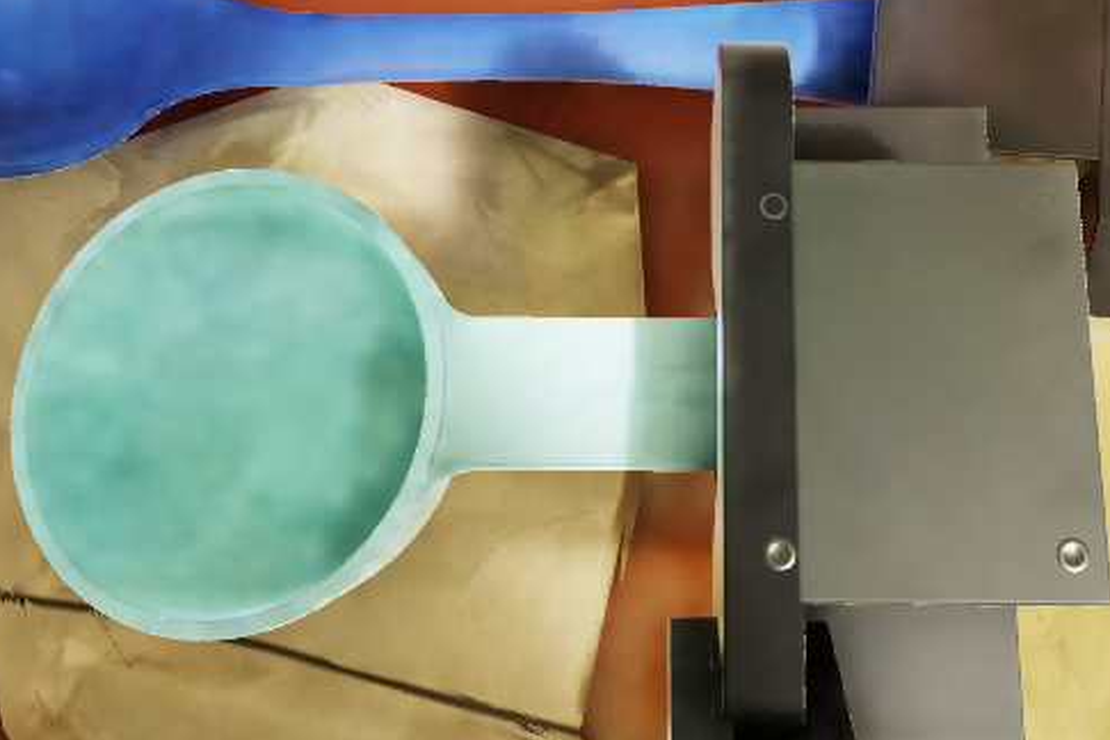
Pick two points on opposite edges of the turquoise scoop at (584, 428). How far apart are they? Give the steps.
Actual span ≈ 15.9 cm
Endpoints: (13, 477), (1093, 385)
Span in pixels = √((1093 − 13)² + (477 − 385)²) = 1084 px
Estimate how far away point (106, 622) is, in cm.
21.3
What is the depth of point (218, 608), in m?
0.146
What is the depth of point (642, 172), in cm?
21.9
